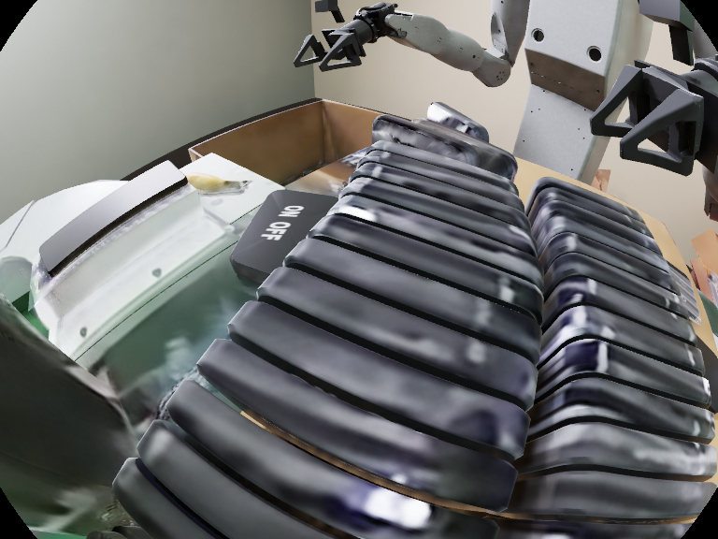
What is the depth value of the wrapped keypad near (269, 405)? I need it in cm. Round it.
6 centimeters.

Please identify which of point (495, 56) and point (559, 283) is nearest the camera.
Point (559, 283).

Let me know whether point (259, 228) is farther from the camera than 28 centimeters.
No.

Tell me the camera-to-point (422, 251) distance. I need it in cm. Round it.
9 centimeters.

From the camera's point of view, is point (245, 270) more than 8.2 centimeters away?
Yes.

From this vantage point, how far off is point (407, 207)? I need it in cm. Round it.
11 centimeters.

